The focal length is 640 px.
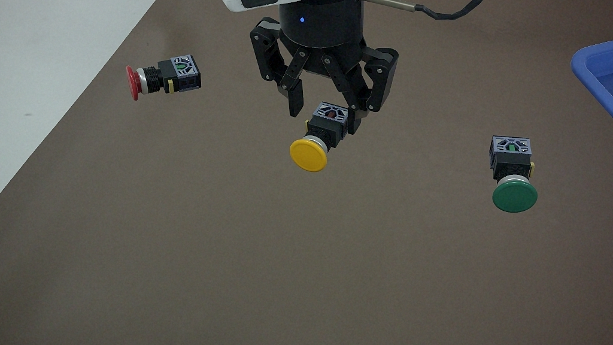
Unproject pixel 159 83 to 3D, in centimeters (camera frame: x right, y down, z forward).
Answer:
(-16.4, -9.9, 71.1)

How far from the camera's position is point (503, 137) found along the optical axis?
2.057ft

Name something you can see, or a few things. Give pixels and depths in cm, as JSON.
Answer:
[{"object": "red push button", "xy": [187, 75], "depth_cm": 71.1}, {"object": "green push button", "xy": [510, 171], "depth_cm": 58.8}, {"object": "yellow push button", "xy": [308, 150], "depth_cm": 62.0}]

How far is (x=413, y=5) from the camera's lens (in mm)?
508

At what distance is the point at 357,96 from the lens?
605mm

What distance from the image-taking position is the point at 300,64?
0.597m

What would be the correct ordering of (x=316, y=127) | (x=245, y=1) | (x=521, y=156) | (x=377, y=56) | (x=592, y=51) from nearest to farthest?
(x=245, y=1), (x=377, y=56), (x=521, y=156), (x=316, y=127), (x=592, y=51)

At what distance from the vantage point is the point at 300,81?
650 millimetres

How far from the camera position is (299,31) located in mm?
539

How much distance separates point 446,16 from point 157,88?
34.4 cm

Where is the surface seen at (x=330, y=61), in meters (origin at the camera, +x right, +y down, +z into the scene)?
(0.021, -0.100, 0.576)

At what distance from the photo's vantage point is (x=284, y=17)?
543 mm

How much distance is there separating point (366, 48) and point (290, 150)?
5.06 inches

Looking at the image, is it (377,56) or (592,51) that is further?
(592,51)

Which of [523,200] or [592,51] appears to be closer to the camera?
[523,200]

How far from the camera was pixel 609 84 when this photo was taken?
0.697 metres

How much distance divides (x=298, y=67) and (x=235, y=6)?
0.404 feet

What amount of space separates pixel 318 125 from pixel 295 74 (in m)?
0.063
